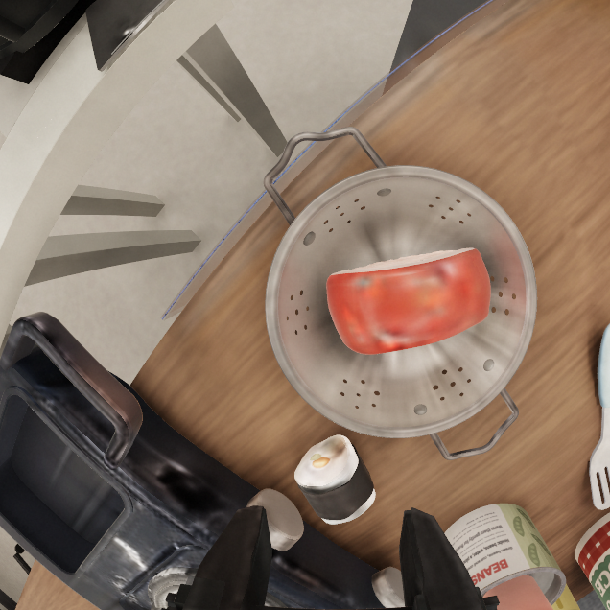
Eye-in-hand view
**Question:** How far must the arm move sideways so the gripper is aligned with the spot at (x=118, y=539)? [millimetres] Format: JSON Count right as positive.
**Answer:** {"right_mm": -110}

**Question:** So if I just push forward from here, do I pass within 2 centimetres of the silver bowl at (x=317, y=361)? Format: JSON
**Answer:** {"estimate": false}

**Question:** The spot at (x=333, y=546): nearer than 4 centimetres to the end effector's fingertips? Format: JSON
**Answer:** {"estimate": false}

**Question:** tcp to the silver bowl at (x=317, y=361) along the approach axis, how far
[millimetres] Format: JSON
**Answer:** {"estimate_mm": 34}

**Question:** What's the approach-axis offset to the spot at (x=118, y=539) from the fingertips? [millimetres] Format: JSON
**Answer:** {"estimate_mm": 12}

